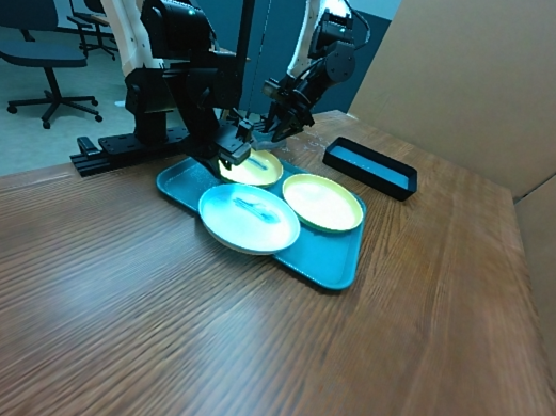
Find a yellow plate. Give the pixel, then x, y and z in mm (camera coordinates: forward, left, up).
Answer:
(314, 210), at (494, -72, -2)

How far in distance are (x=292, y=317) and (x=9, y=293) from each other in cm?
34.3

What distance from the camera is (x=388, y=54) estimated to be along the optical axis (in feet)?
3.322

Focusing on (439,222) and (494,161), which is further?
(494,161)

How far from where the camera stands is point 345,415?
259 millimetres

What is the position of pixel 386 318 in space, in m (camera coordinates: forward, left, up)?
(0.364, -0.159, -0.165)

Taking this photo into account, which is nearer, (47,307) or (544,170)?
(47,307)

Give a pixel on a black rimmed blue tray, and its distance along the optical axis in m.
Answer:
[378,170], 0.746 m

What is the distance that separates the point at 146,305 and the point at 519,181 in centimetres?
131.0

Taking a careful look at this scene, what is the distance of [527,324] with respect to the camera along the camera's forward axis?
44.7cm

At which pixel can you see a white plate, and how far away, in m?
[233,226], 0.370 m

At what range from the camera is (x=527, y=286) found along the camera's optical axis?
0.531m

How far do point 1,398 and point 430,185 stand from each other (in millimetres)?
1001

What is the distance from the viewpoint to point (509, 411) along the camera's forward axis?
0.323 metres

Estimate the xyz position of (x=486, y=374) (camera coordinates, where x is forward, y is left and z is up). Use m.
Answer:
(0.349, -0.279, -0.227)

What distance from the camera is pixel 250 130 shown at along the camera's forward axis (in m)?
0.347

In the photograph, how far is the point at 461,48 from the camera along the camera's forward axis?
88.6 centimetres

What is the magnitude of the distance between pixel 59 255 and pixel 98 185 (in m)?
0.154

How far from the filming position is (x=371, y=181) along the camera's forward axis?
25.55 inches

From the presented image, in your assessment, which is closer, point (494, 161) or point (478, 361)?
point (478, 361)
